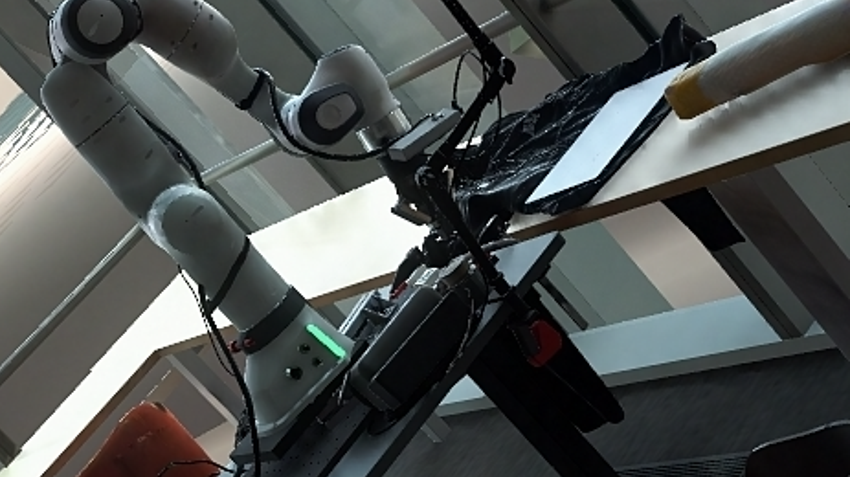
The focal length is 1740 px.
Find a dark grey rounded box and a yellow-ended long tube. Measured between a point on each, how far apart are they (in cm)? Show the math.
Dark grey rounded box: at (406, 345), depth ≈ 259.9 cm
Yellow-ended long tube: at (805, 44), depth ≈ 243.9 cm
Offset in the image plane ≈ 69.4 cm
Depth offset = 259.9 - 243.9 = 16.0 cm
Total distance = √(offset in the image plane² + depth offset²) = √(69.4² + 16.0²) = 71.2 cm
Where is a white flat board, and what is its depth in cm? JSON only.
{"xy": [632, 120], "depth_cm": 286.0}
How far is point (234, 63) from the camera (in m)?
2.793
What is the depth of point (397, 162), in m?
2.841
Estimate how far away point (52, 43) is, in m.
2.697
